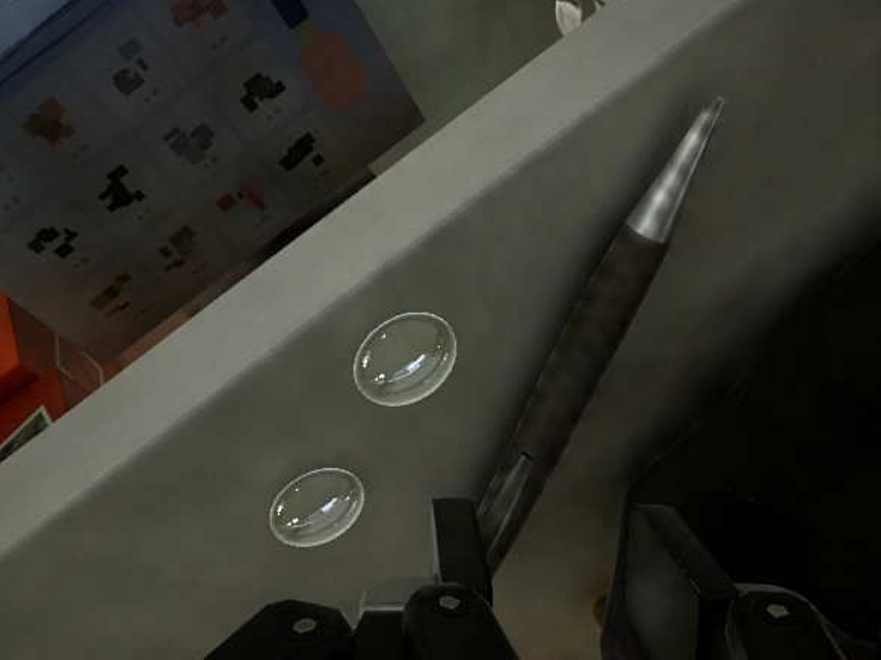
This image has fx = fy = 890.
Input: Robot, how far forward along the tool axis is the blue box at (x=138, y=198) from your fingertips? Answer in mm.
Output: 220
Input: how much to move the arm left or right and up or down so it lines up with the pen
Answer in mm. Positive means right and up.
Output: (+9, +42)
Input: Give the lateral move that would center the gripper on the blue box at (x=138, y=198). Answer in mm. Positive means right.
Output: -135
Input: Can you tell me the distance from the gripper's fingers to the spot at (x=843, y=21)? Answer in mm.
Output: 110
Input: I'd like to know the vertical offset, gripper frame, from my fingers' line to the blue box at (x=138, y=198). Answer in mm. Count up as positive.
Output: +53
Input: In the tool frame, where vertically is the spot at (x=602, y=18) compared with the gripper's line of pointing? Answer in mm. Count up as positive.
Output: +97
Input: Is the spot at (x=162, y=47) leftwards compared to the claw? Return a boolean.
Output: True
